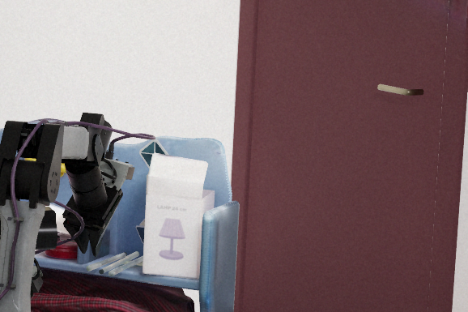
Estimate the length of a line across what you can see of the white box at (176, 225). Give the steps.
Actual size ≈ 21.1 cm
Opposite edges: (171, 276), (183, 158)
Size in the image = √((183 − 171)² + (276 − 158)²) = 119 px
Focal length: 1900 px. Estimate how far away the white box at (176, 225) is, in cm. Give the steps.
Depth = focal length × actual size ÷ size in the image = 1900 × 21.1 ÷ 119 = 336.9 cm
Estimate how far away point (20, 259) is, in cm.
294.3
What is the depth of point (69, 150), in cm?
310.6
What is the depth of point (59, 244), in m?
3.345
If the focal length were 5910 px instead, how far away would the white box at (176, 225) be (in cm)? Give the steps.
Depth = focal length × actual size ÷ size in the image = 5910 × 21.1 ÷ 119 = 1047.9 cm
